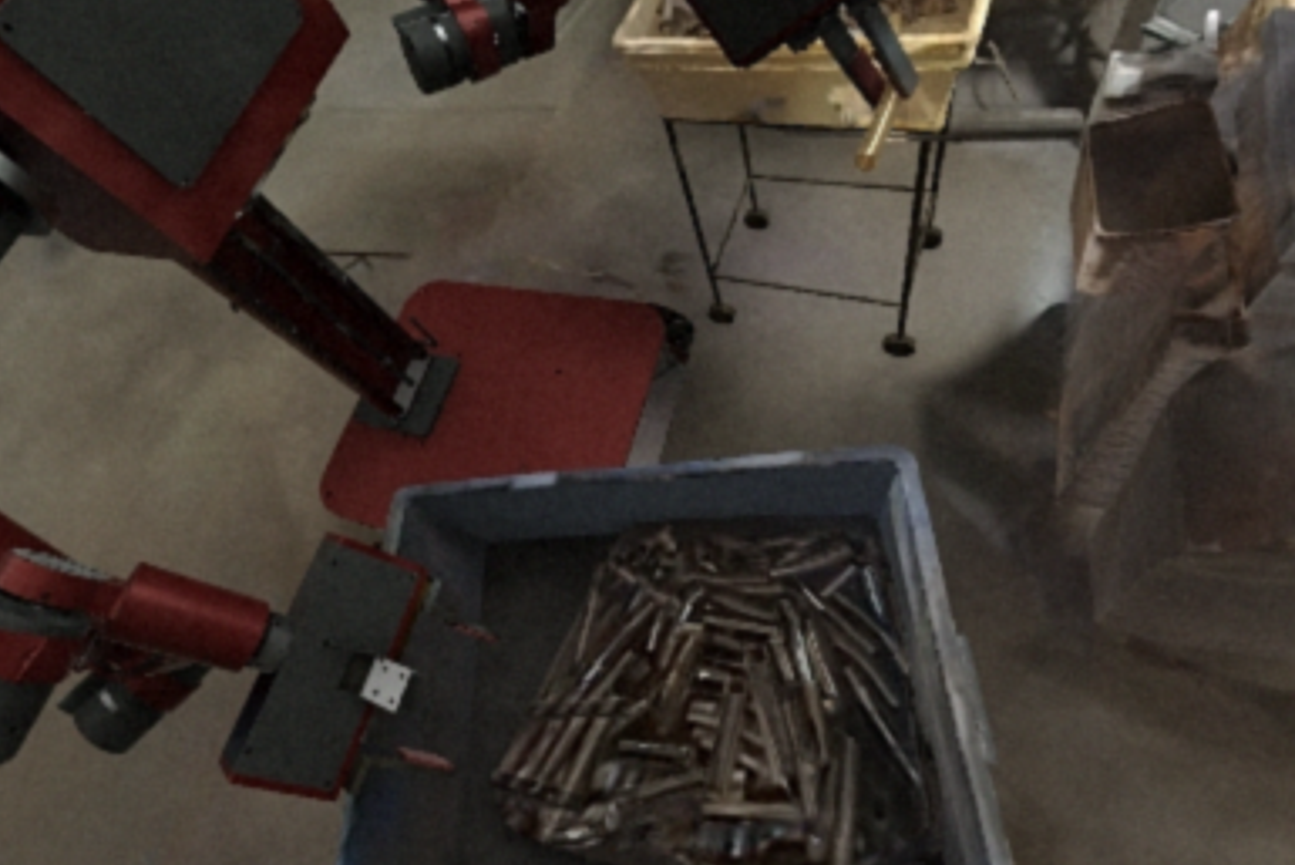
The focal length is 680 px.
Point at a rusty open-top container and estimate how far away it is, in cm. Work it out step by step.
Location: (1182, 173)
Edges: (1125, 115), (1169, 289)
Size in pixels = sqrt((1169 - 1125)**2 + (289 - 115)**2) = 179 px
True size ~ 21.3 cm
Distance = focal length * true size / size in pixels = 680 * 21.3 / 179 = 80.9 cm
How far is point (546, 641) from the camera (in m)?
0.688
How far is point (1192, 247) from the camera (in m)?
0.740
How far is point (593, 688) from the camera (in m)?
0.592
